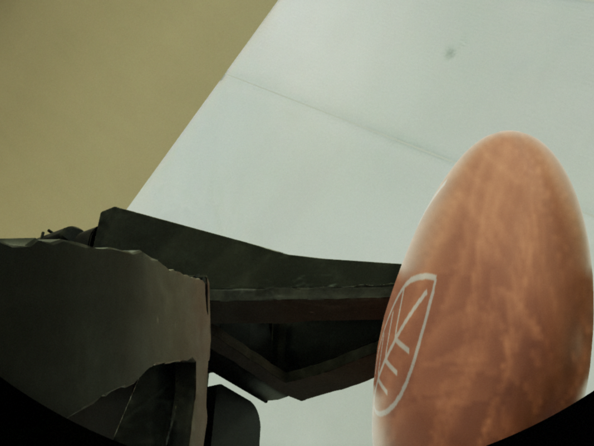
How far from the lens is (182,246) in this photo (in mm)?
149

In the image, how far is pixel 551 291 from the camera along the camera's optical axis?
0.070 metres

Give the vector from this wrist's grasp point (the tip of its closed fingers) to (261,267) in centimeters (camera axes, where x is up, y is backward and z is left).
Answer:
(0.5, -4.7, 2.1)

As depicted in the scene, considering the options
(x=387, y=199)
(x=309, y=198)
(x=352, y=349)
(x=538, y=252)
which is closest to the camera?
(x=538, y=252)

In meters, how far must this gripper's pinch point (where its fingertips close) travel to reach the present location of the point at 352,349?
0.067

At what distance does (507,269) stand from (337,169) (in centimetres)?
33.7

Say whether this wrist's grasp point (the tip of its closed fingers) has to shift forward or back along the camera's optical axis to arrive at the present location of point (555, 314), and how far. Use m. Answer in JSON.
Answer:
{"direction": "back", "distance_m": 0.026}

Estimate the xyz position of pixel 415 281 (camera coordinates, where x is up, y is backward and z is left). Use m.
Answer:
(-0.007, -0.092, -0.015)

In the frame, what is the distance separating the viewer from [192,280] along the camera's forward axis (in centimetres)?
8.1

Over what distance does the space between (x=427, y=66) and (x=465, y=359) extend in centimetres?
34.4

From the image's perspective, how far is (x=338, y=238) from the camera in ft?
1.250

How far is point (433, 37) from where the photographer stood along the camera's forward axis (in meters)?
0.410

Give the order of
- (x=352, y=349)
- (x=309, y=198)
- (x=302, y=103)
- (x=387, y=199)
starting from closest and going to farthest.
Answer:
(x=352, y=349), (x=387, y=199), (x=309, y=198), (x=302, y=103)

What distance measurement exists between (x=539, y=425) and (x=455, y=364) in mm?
65

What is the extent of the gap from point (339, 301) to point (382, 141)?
268 millimetres

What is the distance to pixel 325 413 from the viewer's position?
0.333 meters

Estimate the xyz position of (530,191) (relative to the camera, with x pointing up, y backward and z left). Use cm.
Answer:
(0.3, -7.3, -2.3)

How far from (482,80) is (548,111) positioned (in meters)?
0.046

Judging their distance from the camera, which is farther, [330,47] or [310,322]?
[330,47]

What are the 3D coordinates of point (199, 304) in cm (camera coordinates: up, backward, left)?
(-1.0, -8.6, 1.2)

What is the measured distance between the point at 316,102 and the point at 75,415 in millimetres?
332

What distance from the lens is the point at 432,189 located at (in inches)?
14.05

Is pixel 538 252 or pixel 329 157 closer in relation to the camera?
pixel 538 252

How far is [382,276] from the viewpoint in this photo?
138mm

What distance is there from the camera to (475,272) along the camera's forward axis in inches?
2.98

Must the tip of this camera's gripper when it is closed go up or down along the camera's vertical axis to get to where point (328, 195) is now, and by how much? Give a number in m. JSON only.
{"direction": "up", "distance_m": 0.028}

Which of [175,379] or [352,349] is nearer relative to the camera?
[175,379]
